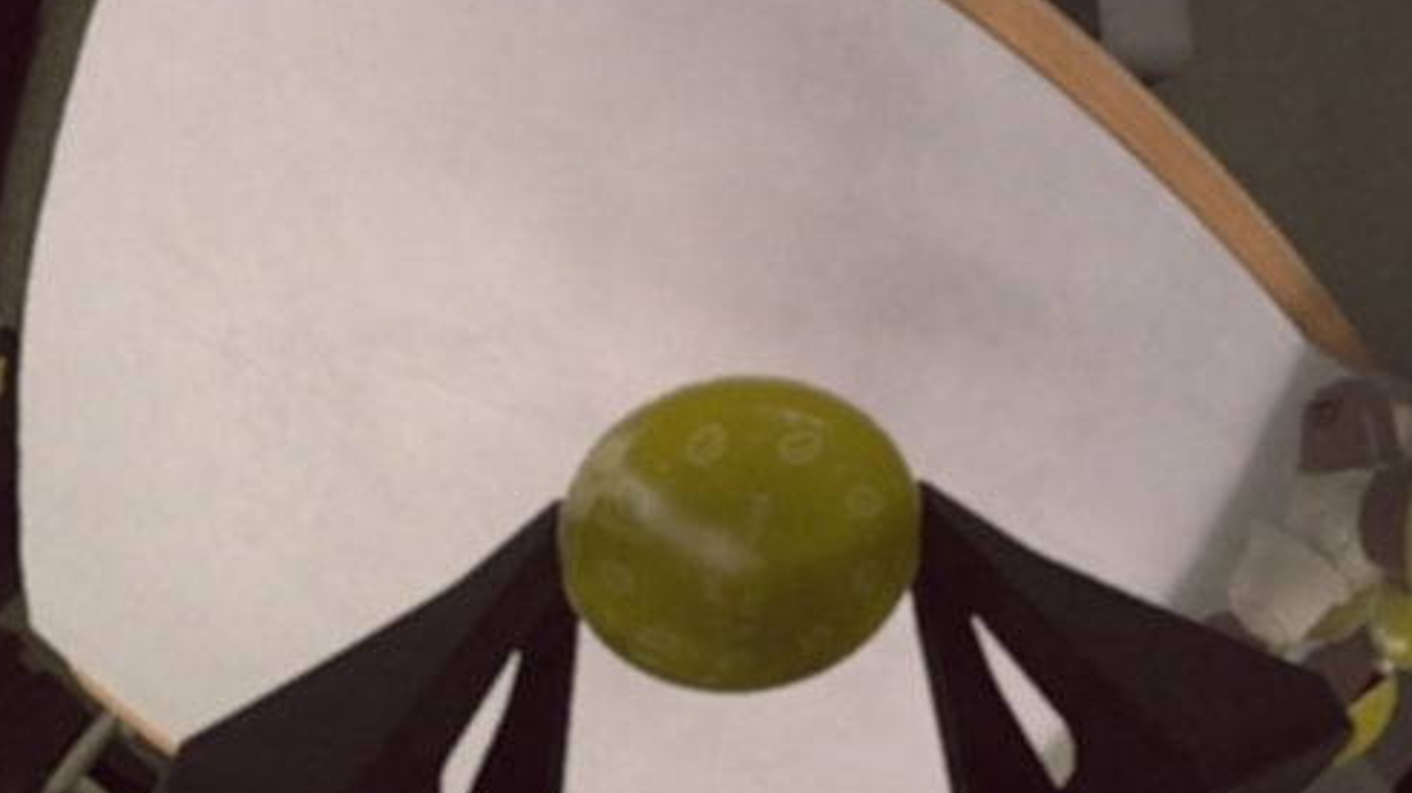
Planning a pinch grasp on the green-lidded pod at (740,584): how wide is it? 0.055m.
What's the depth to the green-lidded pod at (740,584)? 0.098m.
